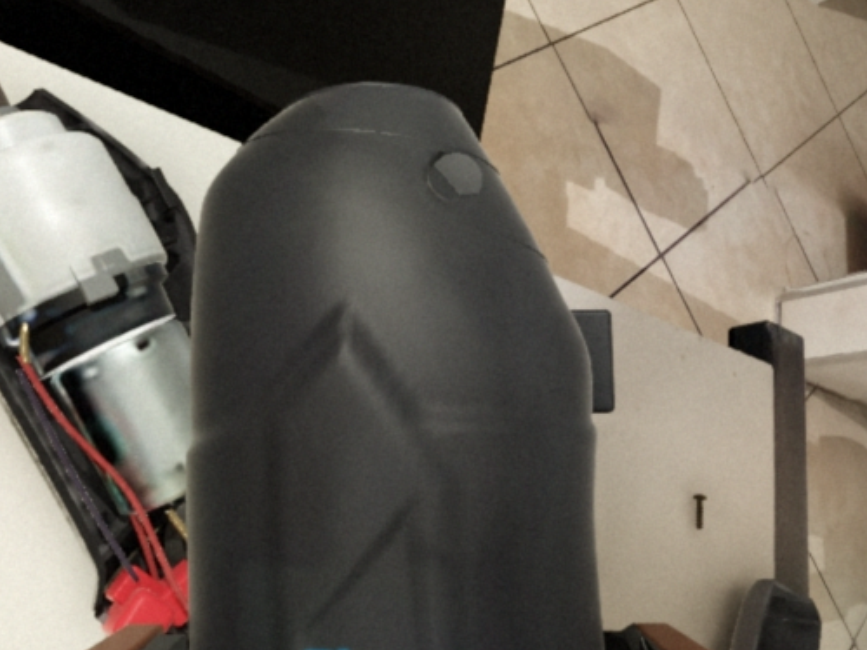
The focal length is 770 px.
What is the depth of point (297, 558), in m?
0.069
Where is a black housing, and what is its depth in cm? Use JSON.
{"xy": [423, 626], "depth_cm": 6.8}
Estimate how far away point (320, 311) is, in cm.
7.2
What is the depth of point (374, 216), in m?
0.075
